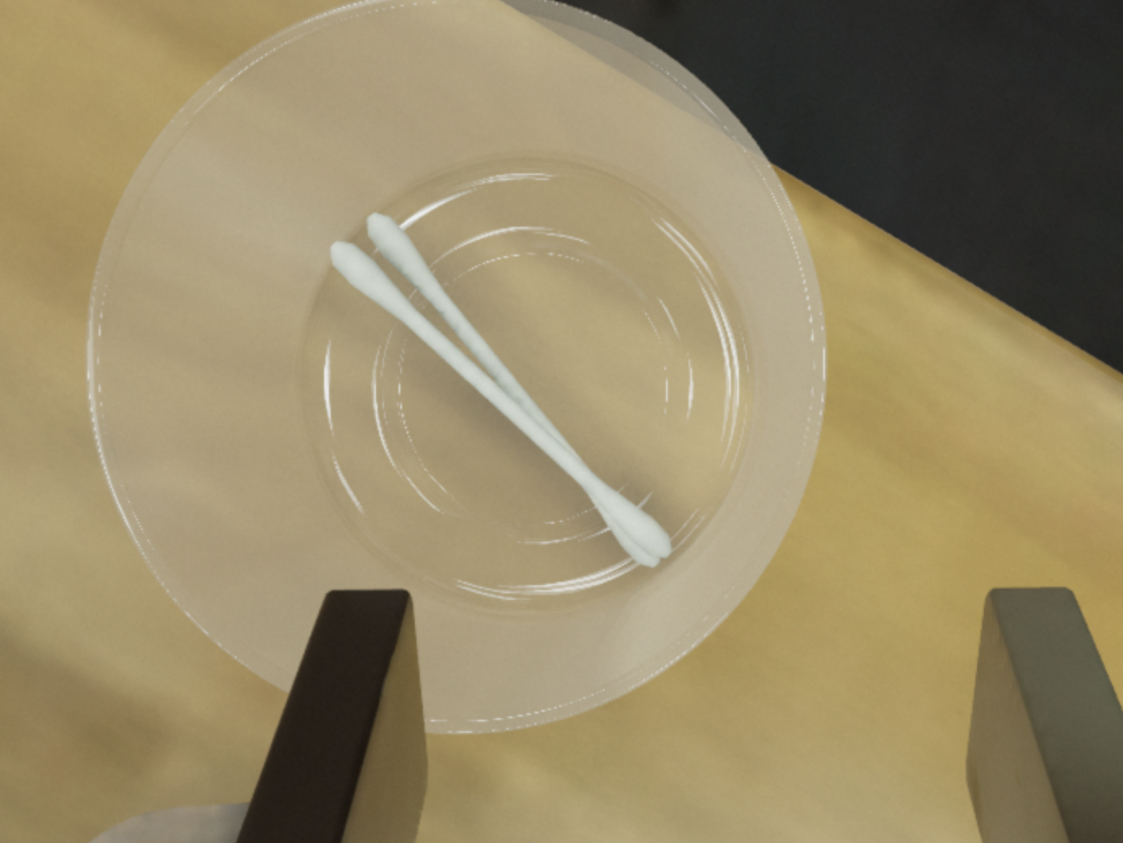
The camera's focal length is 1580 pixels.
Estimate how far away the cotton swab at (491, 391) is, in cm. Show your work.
Physical size ≈ 7.6 cm
Edges: (333, 244), (669, 555)
Apparent size = √((669 − 333)² + (555 − 244)²) = 458 px
Depth = focal length × physical size / apparent size = 1580 × 7.6 / 458 = 26.2 cm
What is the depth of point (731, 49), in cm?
100.9
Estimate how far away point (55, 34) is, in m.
0.282
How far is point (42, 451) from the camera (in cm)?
28.6
